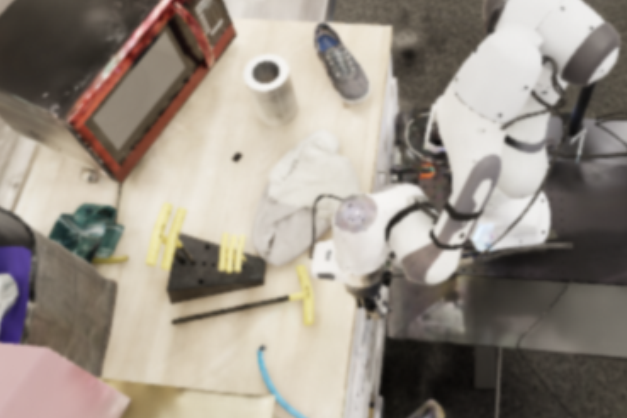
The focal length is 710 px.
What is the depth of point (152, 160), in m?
1.67
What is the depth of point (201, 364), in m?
1.44
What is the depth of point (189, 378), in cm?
142.4
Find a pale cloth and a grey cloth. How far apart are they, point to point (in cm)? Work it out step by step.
Pale cloth: at (315, 163), depth ≈ 159.5 cm
Grey cloth: at (286, 226), depth ≈ 154.0 cm
Difference in the image plane ≈ 14.8 cm
Depth difference = 159.5 - 154.0 = 5.5 cm
Distance = sqrt(difference in the image plane^2 + depth difference^2) = sqrt(14.8^2 + 5.5^2) = 15.8 cm
